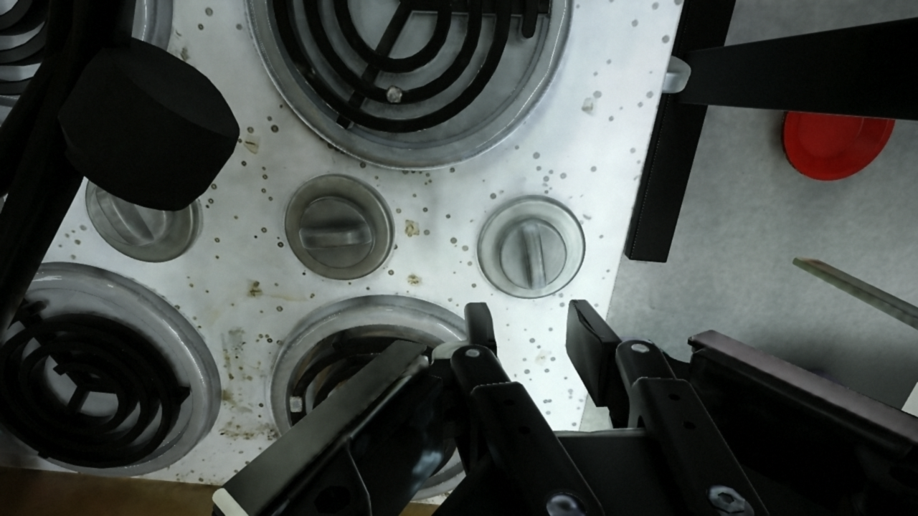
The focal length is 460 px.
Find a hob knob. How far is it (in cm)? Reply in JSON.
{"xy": [531, 254], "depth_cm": 20.8}
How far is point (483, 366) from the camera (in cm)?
11.6
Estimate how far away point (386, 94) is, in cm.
18.7
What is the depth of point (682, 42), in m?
0.676
